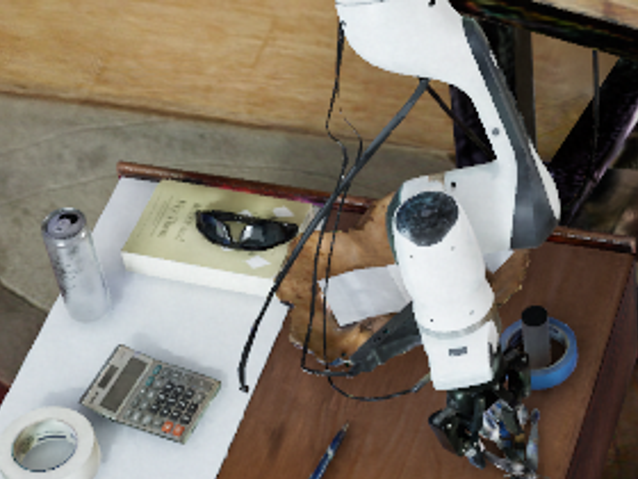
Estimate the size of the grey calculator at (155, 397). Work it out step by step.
Actual span ~ 14.3 cm
Edges: (95, 375), (203, 415)
Span in pixels = sqrt((203 - 95)**2 + (415 - 375)**2) = 115 px
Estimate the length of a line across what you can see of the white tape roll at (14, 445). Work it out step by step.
Actual span ~ 11.6 cm
Edges: (1, 474), (95, 436)
Span in pixels = sqrt((95 - 1)**2 + (474 - 436)**2) = 101 px
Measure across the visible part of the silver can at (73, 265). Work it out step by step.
Actual span ~ 5.7 cm
Edges: (54, 272), (99, 257)
Span in pixels = sqrt((99 - 54)**2 + (272 - 257)**2) = 47 px
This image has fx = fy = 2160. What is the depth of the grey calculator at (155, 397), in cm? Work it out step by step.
Depth = focal length * actual span / span in pixels = 2160 * 14.3 / 115 = 268.6 cm
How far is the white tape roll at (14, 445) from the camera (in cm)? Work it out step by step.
Depth = focal length * actual span / span in pixels = 2160 * 11.6 / 101 = 248.1 cm
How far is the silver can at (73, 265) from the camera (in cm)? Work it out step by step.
Depth = focal length * actual span / span in pixels = 2160 * 5.7 / 47 = 262.0 cm
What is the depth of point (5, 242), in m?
3.351
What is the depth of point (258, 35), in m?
3.636
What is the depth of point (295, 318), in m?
2.598
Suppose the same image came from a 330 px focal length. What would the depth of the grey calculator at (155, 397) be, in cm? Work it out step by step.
Depth = focal length * actual span / span in pixels = 330 * 14.3 / 115 = 41.0 cm
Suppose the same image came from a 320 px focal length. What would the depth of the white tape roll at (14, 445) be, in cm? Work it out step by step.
Depth = focal length * actual span / span in pixels = 320 * 11.6 / 101 = 36.8 cm
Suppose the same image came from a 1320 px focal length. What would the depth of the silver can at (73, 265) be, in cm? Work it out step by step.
Depth = focal length * actual span / span in pixels = 1320 * 5.7 / 47 = 160.1 cm
